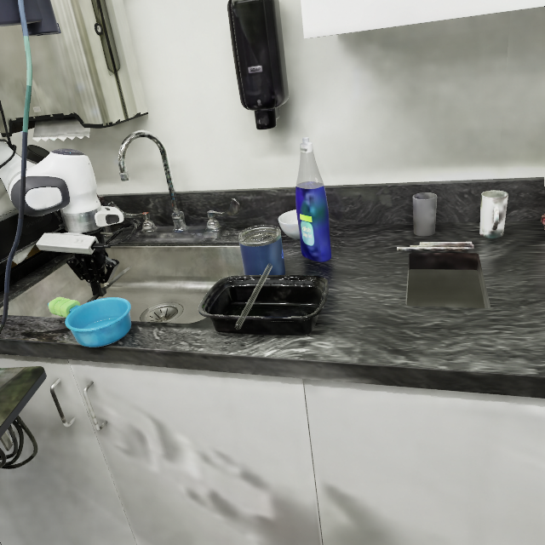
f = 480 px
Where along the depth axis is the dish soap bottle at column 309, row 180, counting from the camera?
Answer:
~1015 mm
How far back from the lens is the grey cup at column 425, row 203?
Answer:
~1105 mm
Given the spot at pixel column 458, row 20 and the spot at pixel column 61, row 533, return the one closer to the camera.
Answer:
the spot at pixel column 458, row 20
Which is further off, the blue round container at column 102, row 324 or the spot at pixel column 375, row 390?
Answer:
the blue round container at column 102, row 324
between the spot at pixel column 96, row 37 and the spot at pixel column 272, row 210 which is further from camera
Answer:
the spot at pixel column 272, row 210
